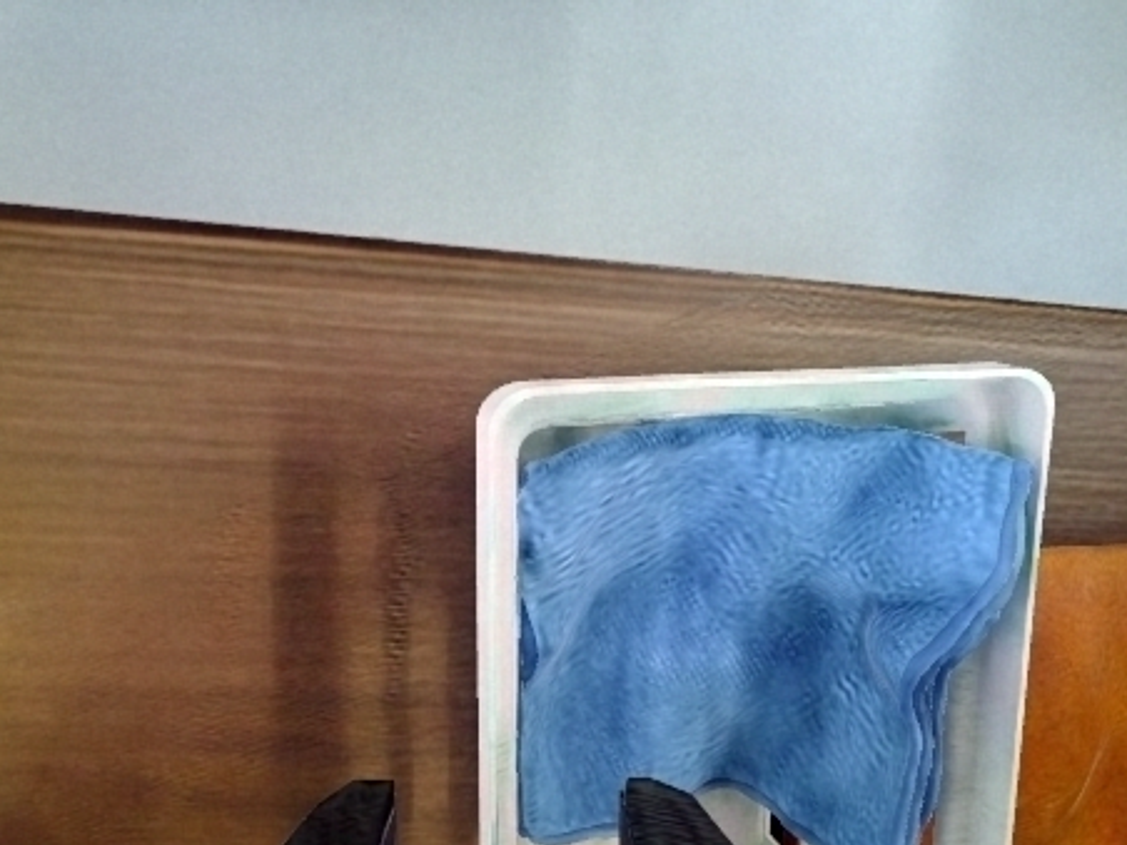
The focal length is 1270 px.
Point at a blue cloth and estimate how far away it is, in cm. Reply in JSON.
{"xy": [764, 684], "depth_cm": 26.4}
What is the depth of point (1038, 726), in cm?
28.6
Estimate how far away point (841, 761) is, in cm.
26.2
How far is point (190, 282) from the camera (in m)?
0.24
